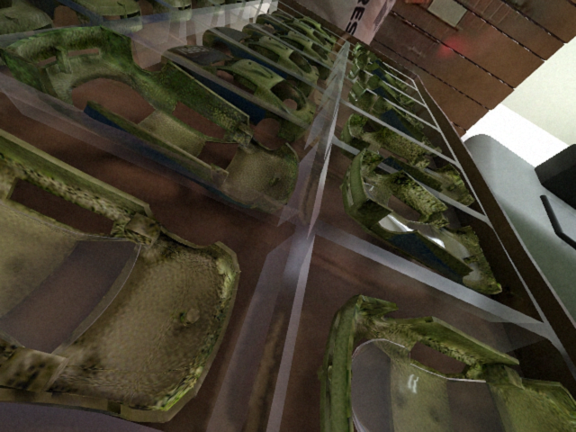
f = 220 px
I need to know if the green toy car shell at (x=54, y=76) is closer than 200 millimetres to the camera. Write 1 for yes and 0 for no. 1
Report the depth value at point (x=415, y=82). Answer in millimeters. 422 millimetres
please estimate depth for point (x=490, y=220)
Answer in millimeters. 170 millimetres
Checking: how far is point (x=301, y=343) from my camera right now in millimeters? 88 millimetres
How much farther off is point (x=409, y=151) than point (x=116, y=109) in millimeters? 83 millimetres
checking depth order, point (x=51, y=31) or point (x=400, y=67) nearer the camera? Point (x=51, y=31)
